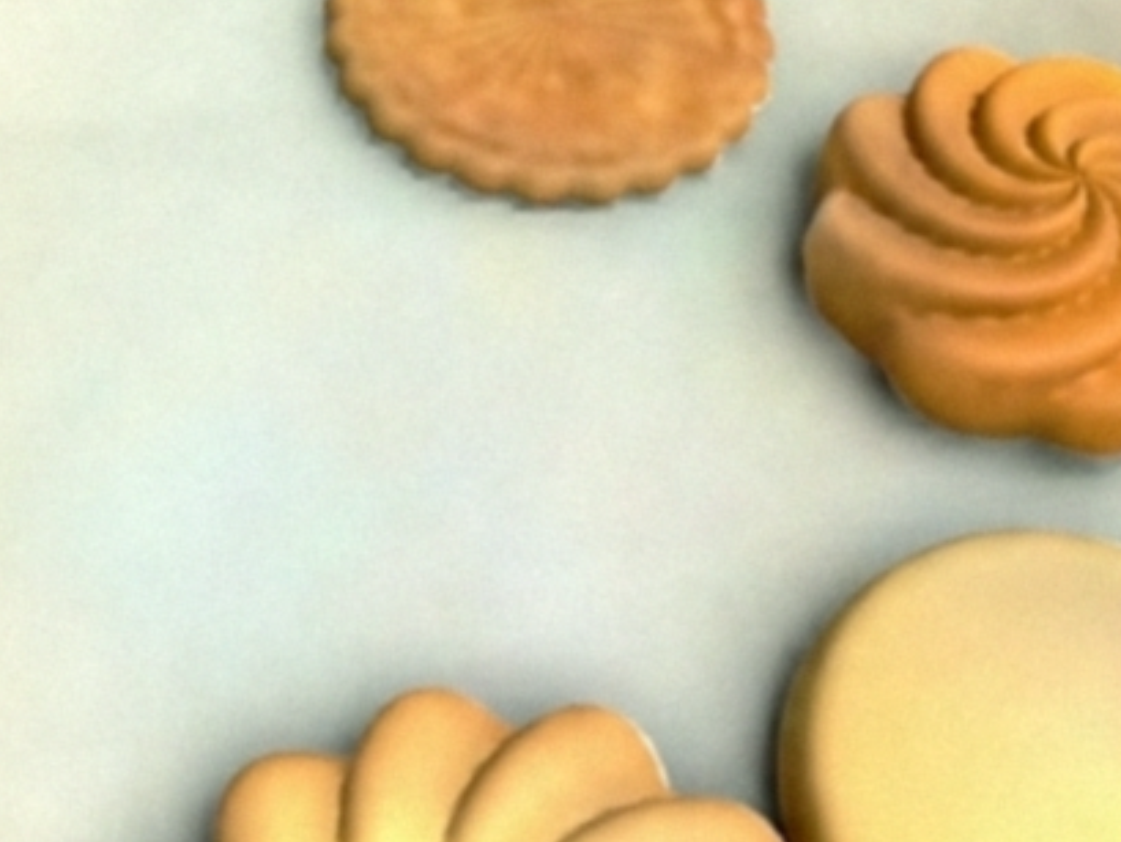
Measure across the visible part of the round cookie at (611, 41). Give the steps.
True size ≈ 4.3 cm
Edges: (328, 28), (775, 50)
Apparent size = √((775 - 328)² + (50 - 28)²) = 448 px
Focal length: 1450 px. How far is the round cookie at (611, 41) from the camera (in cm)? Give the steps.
Distance from the camera = focal length × true size / apparent size = 1450 × 4.3 / 448 = 13.9 cm
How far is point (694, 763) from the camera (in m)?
0.11
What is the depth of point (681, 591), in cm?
11.3
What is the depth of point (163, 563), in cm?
11.1
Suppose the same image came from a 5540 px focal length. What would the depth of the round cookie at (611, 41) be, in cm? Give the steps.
Distance from the camera = focal length × true size / apparent size = 5540 × 4.3 / 448 = 53.2 cm
